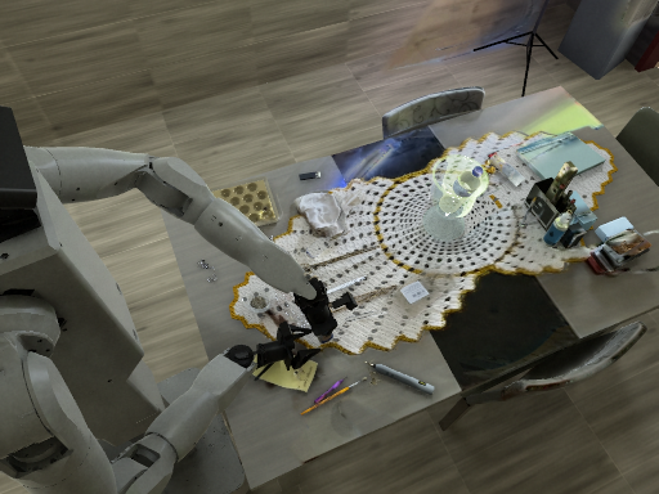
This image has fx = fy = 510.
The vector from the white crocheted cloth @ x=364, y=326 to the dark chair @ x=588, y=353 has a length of 0.72 m.
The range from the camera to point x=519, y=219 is 1.76 m.
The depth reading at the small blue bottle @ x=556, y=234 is 1.64 m.
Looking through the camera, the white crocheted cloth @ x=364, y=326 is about 1.53 m away.
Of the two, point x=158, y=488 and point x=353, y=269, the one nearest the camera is point x=158, y=488.
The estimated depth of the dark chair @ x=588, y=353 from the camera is 1.60 m.
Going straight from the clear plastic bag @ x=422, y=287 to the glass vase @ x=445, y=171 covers 0.37 m.
